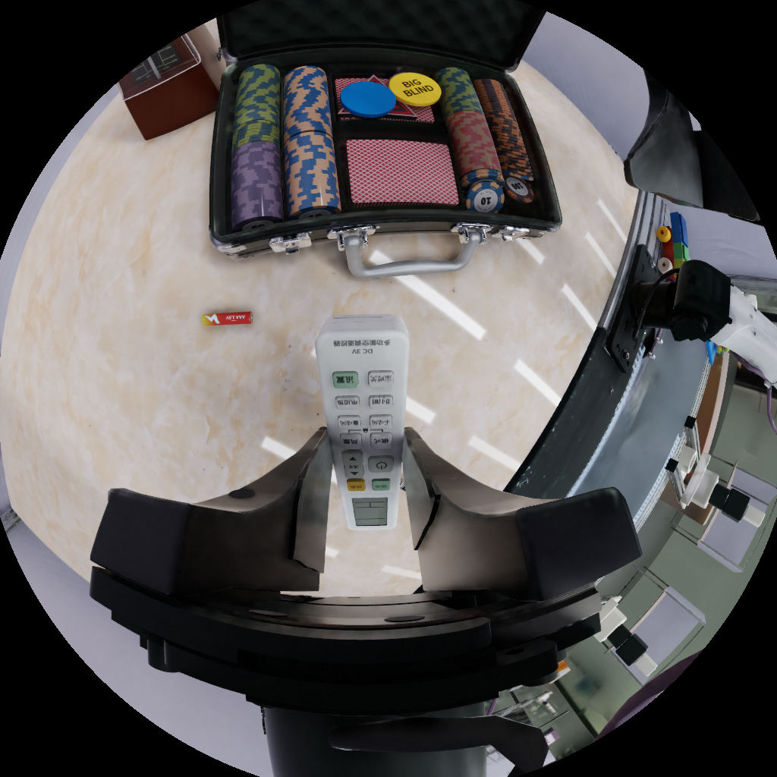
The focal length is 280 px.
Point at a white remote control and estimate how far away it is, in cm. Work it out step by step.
Position in the image: (361, 445)
Opposite edges: (326, 423), (405, 421)
Apparent span = sqrt((405 - 326)^2 + (423 - 421)^2) = 79 px
Real span ≈ 3.5 cm
Distance = focal length * real span / apparent span = 280 * 3.5 / 79 = 12.4 cm
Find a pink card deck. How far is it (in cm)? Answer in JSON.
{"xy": [365, 162], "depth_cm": 17.0}
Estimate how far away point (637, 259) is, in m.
0.261
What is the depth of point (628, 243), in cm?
27.2
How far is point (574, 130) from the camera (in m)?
0.215
